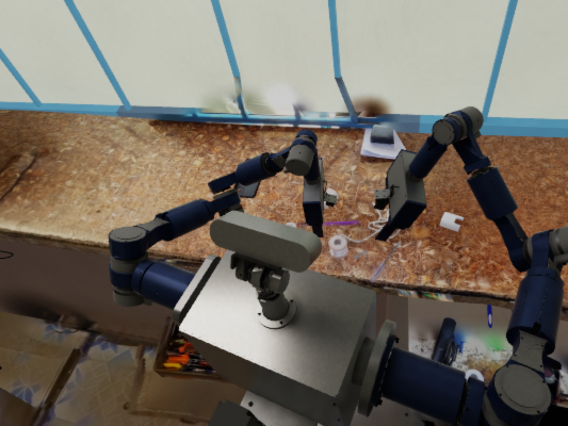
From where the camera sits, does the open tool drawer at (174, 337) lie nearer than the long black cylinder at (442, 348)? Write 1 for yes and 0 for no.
0
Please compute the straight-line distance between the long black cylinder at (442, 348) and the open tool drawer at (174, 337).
108.1cm
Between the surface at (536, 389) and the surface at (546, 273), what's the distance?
21.4cm
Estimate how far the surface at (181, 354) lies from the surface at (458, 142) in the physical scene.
139.0cm
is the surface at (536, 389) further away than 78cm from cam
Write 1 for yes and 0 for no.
0
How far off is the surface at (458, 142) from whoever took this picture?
82.1cm
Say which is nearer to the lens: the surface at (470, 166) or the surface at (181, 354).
the surface at (470, 166)
